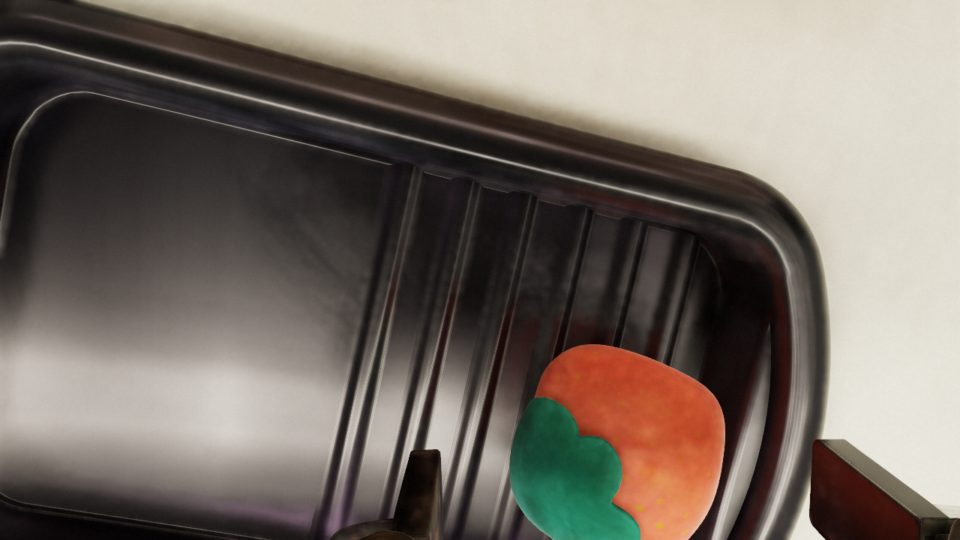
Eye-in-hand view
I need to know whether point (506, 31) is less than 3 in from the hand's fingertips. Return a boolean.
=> false
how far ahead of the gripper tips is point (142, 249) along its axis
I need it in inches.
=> 0.9 in
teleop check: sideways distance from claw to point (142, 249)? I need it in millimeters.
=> left by 128 mm
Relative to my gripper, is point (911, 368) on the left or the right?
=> right
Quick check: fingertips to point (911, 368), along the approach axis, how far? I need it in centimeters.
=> 5.2 cm
